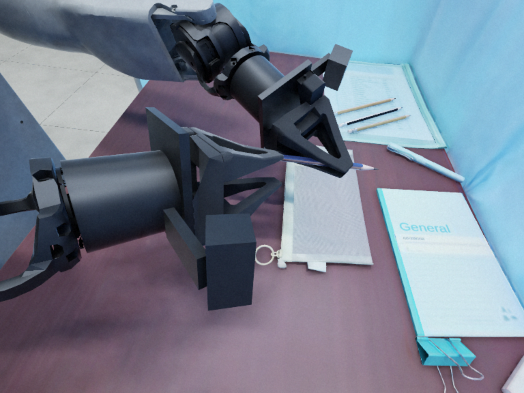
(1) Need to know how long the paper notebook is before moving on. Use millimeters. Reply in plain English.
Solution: In real life, the paper notebook is about 207 millimetres long.
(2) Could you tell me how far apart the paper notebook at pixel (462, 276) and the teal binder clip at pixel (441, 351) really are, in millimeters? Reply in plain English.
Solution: The 3D distance between the paper notebook at pixel (462, 276) and the teal binder clip at pixel (441, 351) comes to 109 millimetres.
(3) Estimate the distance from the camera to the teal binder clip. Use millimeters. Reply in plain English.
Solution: In this image, the depth of the teal binder clip is roughly 268 millimetres.
